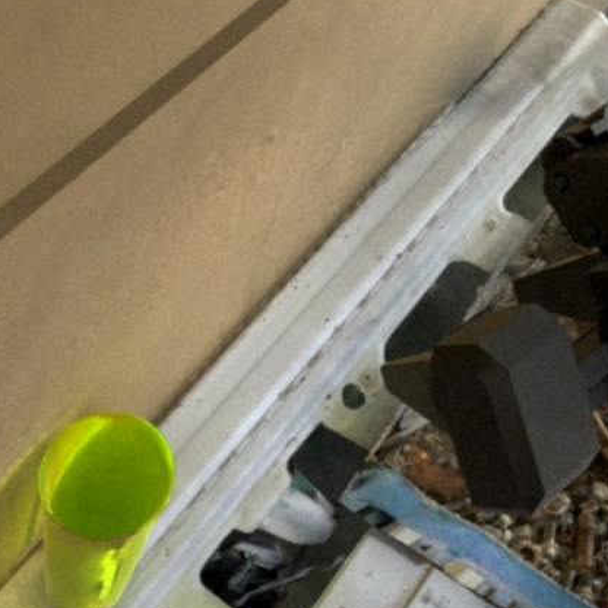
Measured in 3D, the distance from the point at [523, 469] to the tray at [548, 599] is 44.4 cm.
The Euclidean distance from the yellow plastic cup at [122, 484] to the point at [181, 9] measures 30.9 cm.
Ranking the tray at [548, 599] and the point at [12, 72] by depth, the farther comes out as the tray at [548, 599].
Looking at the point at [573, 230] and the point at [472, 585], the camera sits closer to the point at [573, 230].
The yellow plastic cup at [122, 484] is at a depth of 76.7 cm.
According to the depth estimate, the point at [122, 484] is 76.7 cm from the camera.
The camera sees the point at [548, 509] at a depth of 86.8 cm.
